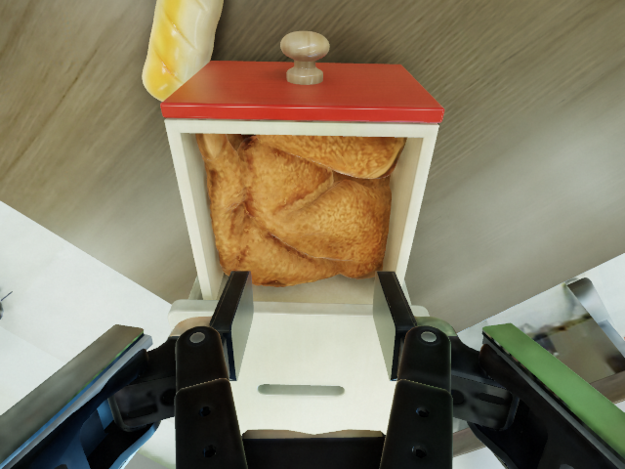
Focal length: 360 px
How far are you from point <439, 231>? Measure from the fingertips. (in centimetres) 18.5
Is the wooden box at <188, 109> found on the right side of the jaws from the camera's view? no
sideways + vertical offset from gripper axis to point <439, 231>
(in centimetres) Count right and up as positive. [10.5, -3.7]
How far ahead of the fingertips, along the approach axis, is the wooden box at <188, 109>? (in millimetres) 25
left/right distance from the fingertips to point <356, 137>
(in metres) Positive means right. 0.022
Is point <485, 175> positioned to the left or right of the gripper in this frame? right
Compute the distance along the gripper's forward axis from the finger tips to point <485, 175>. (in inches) 5.4
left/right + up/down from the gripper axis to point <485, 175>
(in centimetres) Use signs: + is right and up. [12.8, 1.2]
